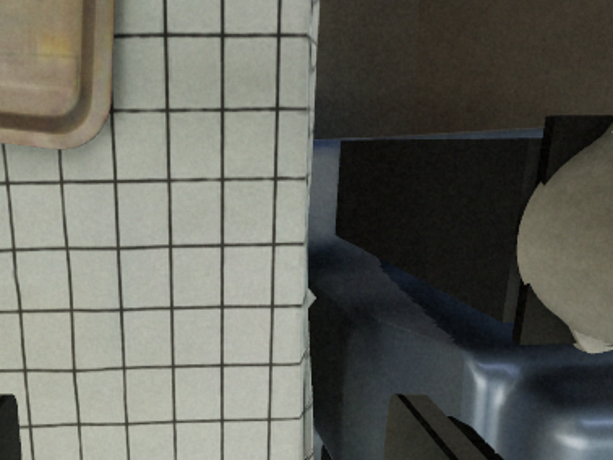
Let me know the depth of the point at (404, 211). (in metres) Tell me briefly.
Somewhere near 0.655m.
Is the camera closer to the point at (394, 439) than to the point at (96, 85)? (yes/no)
Yes
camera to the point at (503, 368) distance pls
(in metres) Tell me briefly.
Around 0.541m.
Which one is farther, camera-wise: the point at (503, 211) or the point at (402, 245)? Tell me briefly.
The point at (402, 245) is farther.
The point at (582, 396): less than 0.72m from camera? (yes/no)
Yes
